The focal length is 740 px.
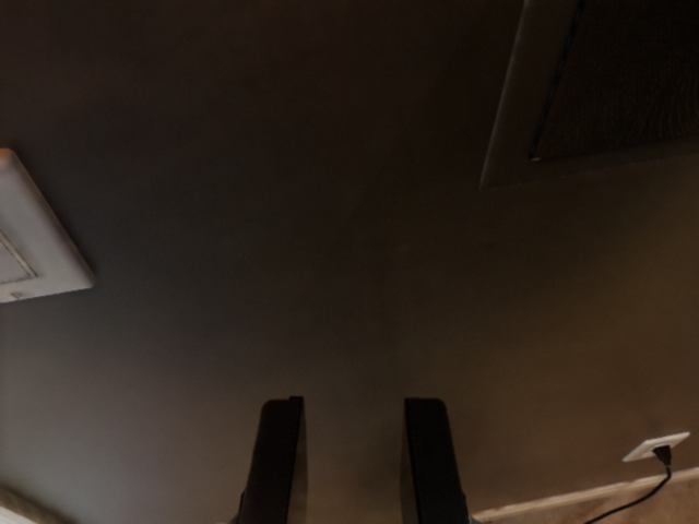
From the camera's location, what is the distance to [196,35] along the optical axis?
0.859ft

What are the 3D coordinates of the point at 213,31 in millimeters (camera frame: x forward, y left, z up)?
(262, 48, 82)

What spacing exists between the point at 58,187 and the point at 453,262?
237 millimetres

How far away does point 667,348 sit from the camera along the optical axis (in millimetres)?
702

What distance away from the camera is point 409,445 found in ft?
0.371

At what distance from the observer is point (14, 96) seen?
0.885ft

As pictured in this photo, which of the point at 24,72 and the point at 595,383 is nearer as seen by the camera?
the point at 24,72

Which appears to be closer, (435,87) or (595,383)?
(435,87)

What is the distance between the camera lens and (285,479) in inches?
4.16

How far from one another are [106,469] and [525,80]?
0.546m

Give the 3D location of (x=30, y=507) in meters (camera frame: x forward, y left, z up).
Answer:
(0.726, 0.314, -0.241)

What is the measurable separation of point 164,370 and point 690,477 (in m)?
1.237

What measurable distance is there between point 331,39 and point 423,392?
448 mm

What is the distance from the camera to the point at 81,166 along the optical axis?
31.0 cm

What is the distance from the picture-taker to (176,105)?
29.0 centimetres

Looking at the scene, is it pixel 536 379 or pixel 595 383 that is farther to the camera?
pixel 595 383

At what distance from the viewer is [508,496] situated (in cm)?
126.0
